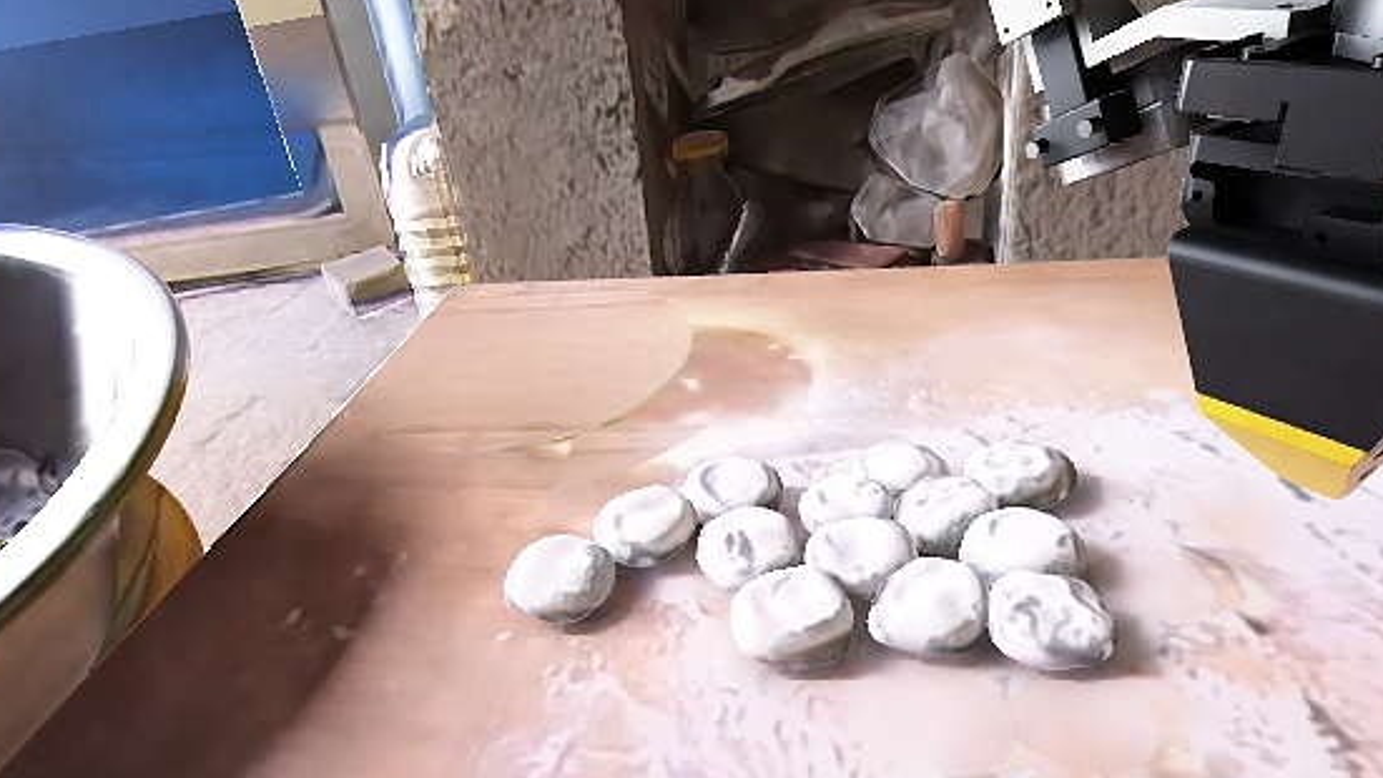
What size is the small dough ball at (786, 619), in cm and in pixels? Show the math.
Physical size ≈ 3.3 cm
Endpoints: (733, 627), (852, 610)
Size in pixels = √((852 - 733)² + (627 - 610)²) = 120 px
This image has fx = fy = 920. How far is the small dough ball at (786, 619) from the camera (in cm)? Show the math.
Depth = focal length × physical size / size in pixels = 920 × 3.3 / 120 = 25.3 cm
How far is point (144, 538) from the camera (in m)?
0.406
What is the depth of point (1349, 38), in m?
0.177
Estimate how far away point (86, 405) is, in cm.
39.4
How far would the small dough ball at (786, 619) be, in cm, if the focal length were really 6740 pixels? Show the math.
Depth = focal length × physical size / size in pixels = 6740 × 3.3 / 120 = 185.3 cm
